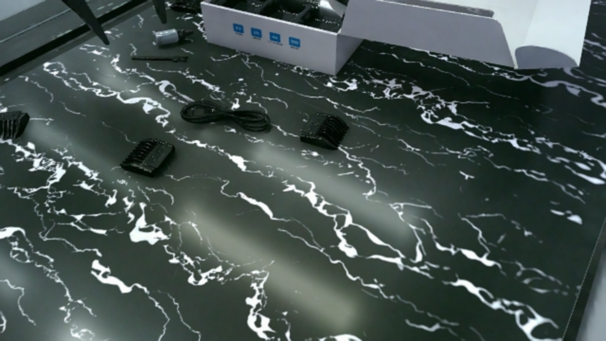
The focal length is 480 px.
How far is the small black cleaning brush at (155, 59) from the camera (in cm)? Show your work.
True span ≈ 8.0 cm
Edge pixels: (131, 59), (187, 59)
Span in the image = 187 − 131 = 56 px
Depth = focal length × true span ÷ span in the image = 480 × 8.0 ÷ 56 = 68.6 cm
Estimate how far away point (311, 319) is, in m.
0.397
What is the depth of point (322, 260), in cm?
43.7
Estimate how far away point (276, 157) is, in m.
0.532
